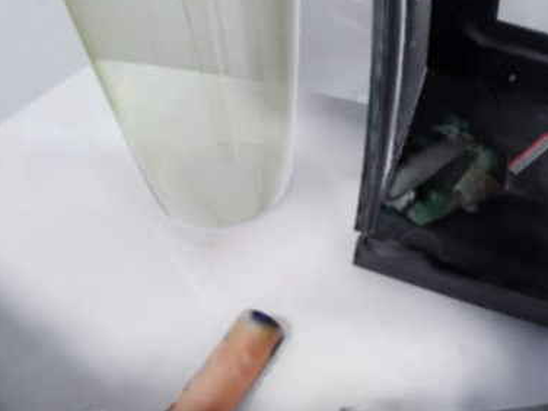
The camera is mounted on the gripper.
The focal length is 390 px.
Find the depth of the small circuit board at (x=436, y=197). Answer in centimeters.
16.0 cm
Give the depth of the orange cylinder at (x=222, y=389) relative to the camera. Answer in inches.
4.1 in
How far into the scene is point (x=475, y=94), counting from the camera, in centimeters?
22.2 cm
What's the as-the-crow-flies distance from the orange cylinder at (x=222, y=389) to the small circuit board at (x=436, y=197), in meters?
0.114 m
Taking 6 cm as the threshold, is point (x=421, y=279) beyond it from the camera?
yes
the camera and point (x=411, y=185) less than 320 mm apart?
yes
